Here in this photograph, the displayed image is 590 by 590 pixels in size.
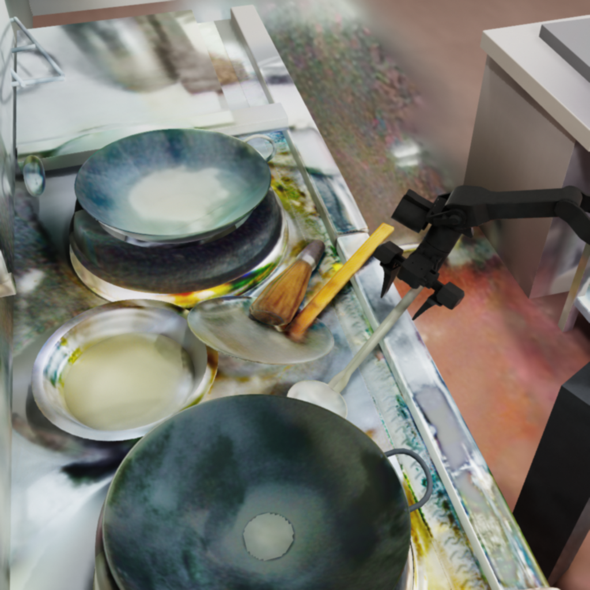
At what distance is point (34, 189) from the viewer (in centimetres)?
176.4

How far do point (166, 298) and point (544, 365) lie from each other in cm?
144.7

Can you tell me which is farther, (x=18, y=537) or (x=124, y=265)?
(x=124, y=265)

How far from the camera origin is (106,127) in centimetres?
209.1

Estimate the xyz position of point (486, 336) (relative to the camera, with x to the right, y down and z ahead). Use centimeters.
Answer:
(66.7, 14.5, 260.8)

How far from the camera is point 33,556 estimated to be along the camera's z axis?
4.052 ft

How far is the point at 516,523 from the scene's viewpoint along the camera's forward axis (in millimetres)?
1229

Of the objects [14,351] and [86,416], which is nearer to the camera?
[86,416]

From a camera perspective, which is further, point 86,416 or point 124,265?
point 124,265

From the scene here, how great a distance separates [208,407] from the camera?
1.243m

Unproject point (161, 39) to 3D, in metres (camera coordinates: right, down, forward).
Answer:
(-0.439, -0.842, 2.468)

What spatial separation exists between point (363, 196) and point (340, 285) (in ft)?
5.386

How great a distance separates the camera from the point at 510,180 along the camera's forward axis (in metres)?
2.712

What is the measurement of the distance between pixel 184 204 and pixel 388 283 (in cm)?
59.9

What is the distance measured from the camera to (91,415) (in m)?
1.415

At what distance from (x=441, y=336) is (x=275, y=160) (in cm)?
94.8

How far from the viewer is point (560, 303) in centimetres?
272.3
